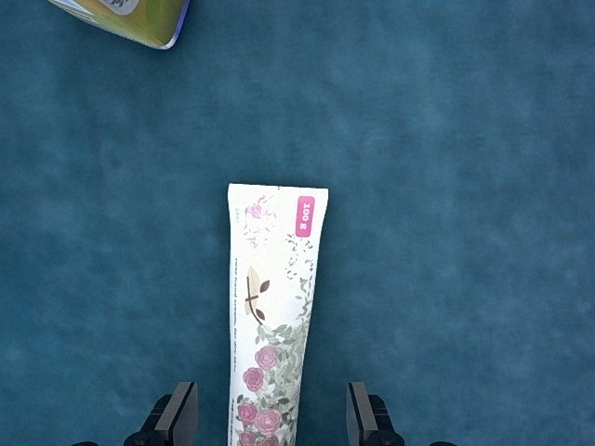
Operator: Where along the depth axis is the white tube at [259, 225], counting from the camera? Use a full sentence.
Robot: Relative to the camera, the white tube at [259, 225] sits at a depth of 0.239m.
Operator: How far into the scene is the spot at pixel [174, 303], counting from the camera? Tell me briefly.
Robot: The spot at pixel [174, 303] sits 0.263m from the camera.
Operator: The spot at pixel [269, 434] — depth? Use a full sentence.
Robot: From where the picture was taken, the spot at pixel [269, 434] is about 0.237m away.
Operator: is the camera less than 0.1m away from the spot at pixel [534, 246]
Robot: no
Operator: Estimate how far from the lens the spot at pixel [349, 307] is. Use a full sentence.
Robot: The picture puts the spot at pixel [349, 307] at a depth of 0.263m.
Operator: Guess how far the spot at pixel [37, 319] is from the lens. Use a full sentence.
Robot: In camera coordinates, the spot at pixel [37, 319] has a depth of 0.265m.
